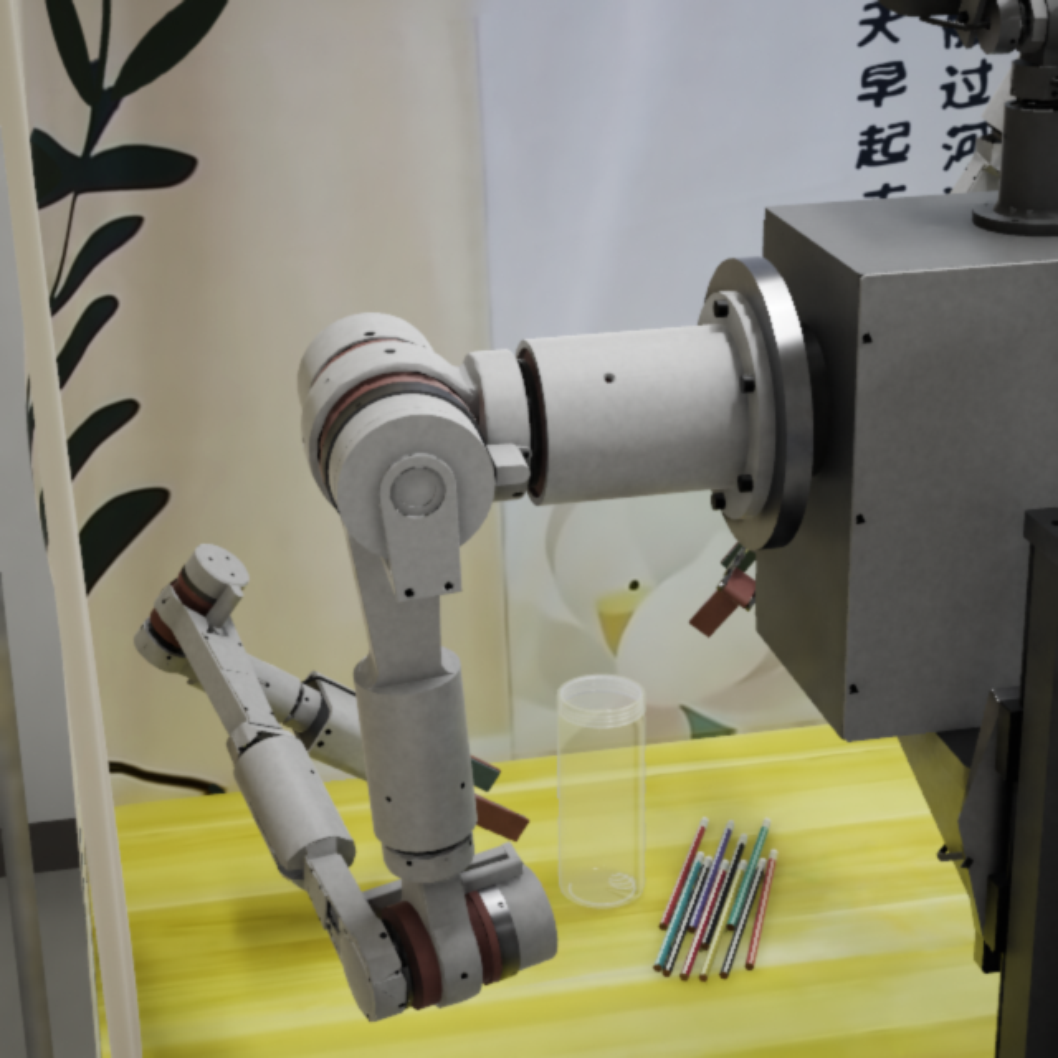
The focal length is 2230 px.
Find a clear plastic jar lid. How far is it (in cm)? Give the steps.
Pixel: (614, 700)
Endpoints: (557, 701), (646, 701)
Size in the image = 646 - 557 = 89 px
Physical size: about 7.1 cm
Distance = focal length * physical size / size in the image = 2230 * 7.1 / 89 = 177.9 cm
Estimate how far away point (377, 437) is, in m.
1.15
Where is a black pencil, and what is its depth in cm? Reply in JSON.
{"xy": [739, 924], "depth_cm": 178.1}
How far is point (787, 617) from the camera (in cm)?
134.8
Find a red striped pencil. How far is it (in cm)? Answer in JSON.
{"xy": [714, 888], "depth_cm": 183.2}
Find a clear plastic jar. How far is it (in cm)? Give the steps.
Pixel: (609, 858)
Endpoints: (558, 811), (644, 811)
Size in the image = 644 - 558 = 86 px
Physical size: about 6.9 cm
Distance = focal length * physical size / size in the image = 2230 * 6.9 / 86 = 178.9 cm
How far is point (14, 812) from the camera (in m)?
2.04
